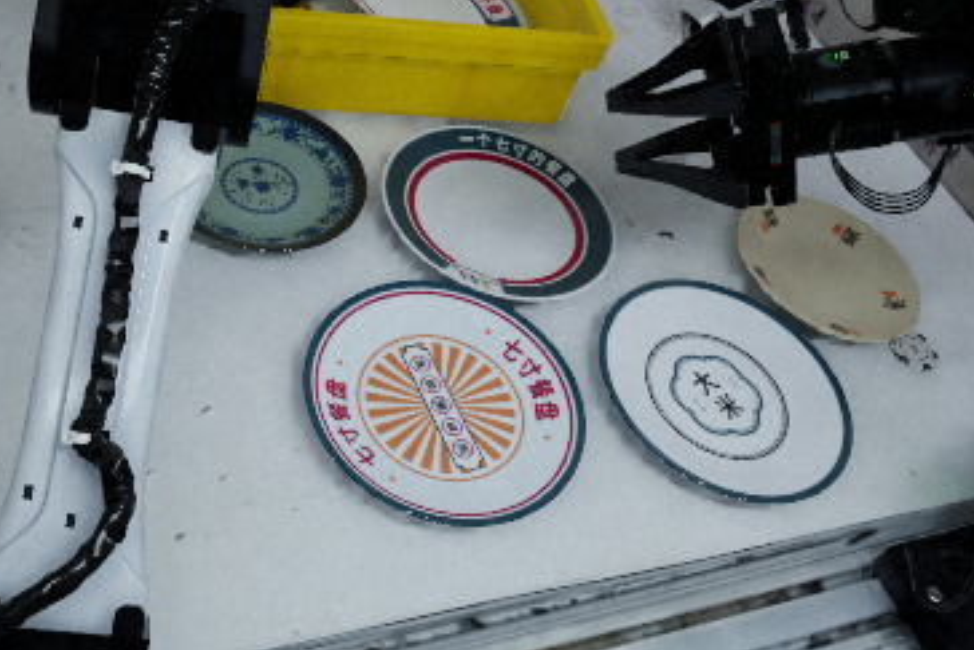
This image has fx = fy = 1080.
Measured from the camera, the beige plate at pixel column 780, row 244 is 0.873 m away.
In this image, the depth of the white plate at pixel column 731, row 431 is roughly 0.726 m.
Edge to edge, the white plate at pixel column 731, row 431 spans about 0.183 m.
